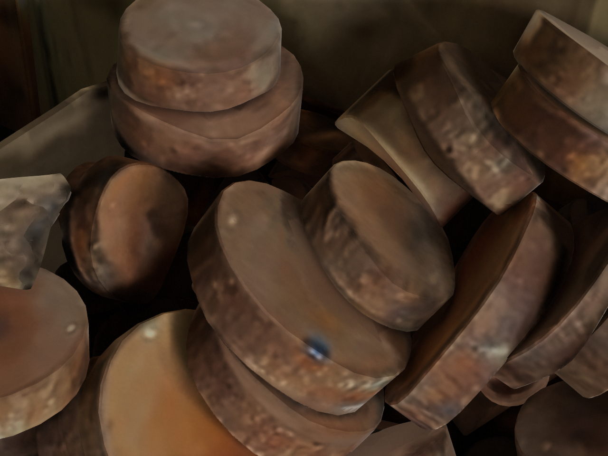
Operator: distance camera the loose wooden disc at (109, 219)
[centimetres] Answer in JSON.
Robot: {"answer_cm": 44.3}
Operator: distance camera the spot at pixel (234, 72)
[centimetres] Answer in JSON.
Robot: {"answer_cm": 45.4}
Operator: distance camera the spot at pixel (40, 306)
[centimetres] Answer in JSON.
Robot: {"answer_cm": 42.5}
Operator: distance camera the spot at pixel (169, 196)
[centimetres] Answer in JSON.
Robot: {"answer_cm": 46.6}
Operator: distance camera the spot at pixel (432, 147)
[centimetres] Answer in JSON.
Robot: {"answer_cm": 40.7}
